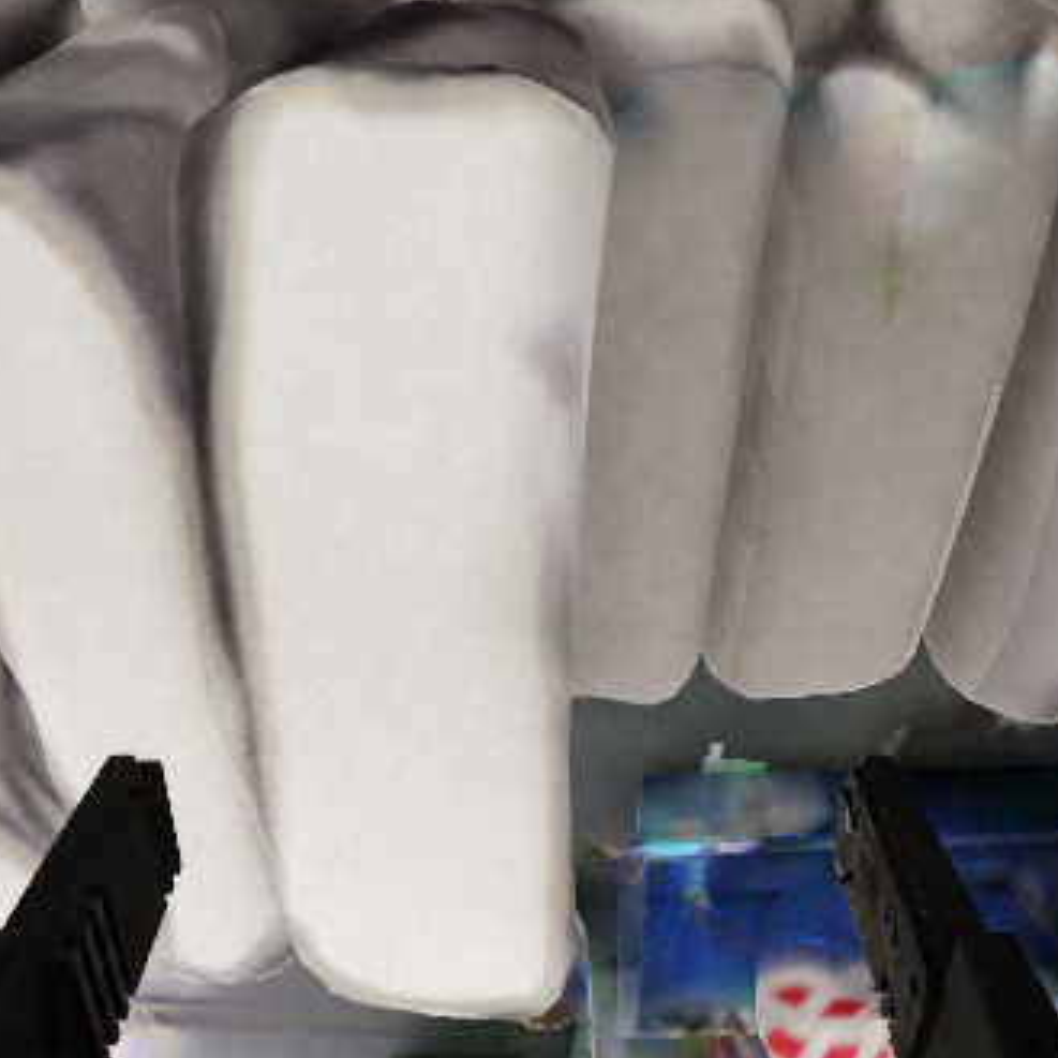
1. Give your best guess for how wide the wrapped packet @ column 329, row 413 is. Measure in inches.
roughly 2.2 in
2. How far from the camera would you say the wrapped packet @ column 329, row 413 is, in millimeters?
157 mm from the camera.
